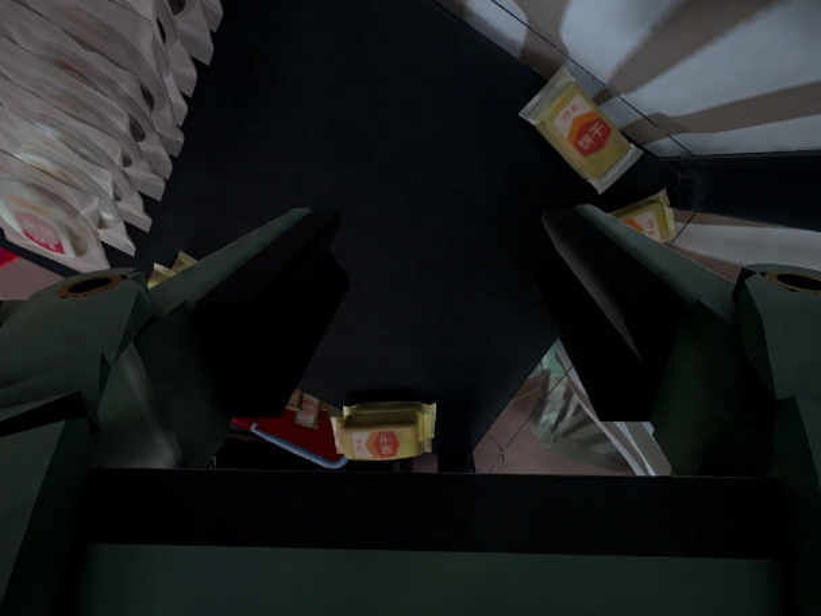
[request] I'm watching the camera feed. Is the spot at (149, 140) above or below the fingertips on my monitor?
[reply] Above
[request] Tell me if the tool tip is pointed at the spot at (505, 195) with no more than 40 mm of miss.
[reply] Nope
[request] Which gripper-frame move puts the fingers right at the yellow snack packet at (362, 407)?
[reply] Left: 77 mm, then down: 231 mm, then forward: 182 mm
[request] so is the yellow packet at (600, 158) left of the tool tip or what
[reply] Nope
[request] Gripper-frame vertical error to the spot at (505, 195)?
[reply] Down: 34 mm
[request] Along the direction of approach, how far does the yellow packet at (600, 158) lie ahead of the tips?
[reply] Approx. 210 mm
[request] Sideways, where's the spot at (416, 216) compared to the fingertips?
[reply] Left: 23 mm
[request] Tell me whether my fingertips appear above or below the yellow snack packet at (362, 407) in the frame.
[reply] Above
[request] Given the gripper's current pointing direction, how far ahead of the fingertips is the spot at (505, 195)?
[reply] Approx. 227 mm
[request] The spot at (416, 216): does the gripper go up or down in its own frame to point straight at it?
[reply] Down
